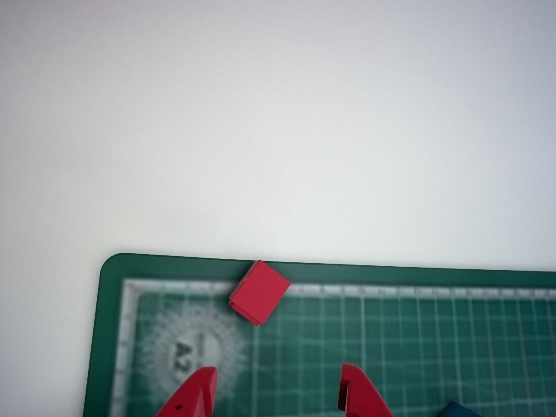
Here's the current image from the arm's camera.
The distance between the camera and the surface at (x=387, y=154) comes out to seven inches.
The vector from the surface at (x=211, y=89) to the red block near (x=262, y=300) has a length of four inches.
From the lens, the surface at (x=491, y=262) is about seven inches away.
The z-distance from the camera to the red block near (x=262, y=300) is five inches.
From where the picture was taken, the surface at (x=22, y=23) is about six inches away.
